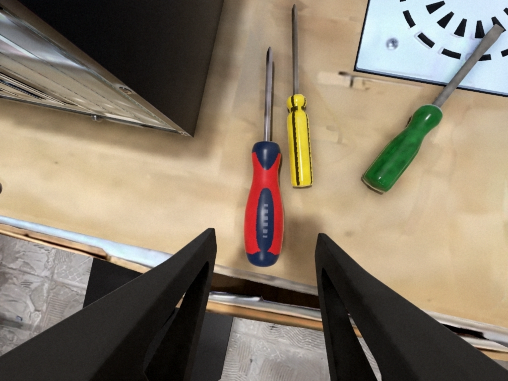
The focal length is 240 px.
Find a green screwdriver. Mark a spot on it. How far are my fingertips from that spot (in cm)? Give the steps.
Where the fingertips would meet: at (265, 241), depth: about 11.0 cm
Green screwdriver: at (402, 149), depth: about 16.4 cm
Ahead = object depth - fingertip depth = 16.4 - 11.0 = 5.4 cm
Right of the fingertips: about 9.7 cm
Down from the fingertips: about -5.2 cm
Straight-line distance = sqrt(ahead^2 + right^2 + down^2) = sqrt(5.4^2 + 9.7^2 + (-5.2)^2) = 12.3 cm
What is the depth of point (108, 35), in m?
0.089
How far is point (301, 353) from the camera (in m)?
1.131
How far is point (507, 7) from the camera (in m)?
0.178
